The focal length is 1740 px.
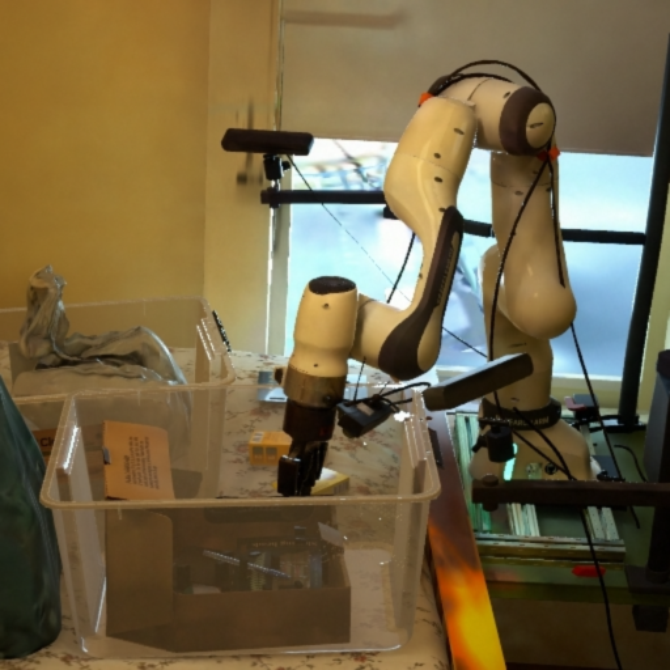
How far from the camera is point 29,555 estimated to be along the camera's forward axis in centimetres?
238.7

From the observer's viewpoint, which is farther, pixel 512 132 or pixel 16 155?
pixel 16 155

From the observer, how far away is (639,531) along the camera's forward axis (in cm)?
287.8

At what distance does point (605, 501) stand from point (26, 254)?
1798mm

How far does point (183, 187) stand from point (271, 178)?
35.7cm

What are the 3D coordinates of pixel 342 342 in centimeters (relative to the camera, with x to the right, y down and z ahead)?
(1.0, 1.0, 248.0)

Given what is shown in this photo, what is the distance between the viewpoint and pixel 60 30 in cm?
338.5

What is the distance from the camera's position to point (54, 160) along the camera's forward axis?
3482 mm

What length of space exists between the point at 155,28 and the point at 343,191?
0.521 m

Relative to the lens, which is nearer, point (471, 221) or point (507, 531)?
point (507, 531)

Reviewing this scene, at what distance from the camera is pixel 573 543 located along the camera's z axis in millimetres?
2764

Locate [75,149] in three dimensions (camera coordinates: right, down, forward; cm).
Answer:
(-51.8, -36.9, 347.3)

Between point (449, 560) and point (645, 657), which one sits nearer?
point (449, 560)

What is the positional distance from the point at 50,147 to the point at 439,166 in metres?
1.180

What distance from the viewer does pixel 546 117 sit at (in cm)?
259.7

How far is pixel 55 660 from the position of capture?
7.890 feet

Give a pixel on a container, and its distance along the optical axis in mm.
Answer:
[203,357], 2903 mm

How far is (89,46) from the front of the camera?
339.4 cm
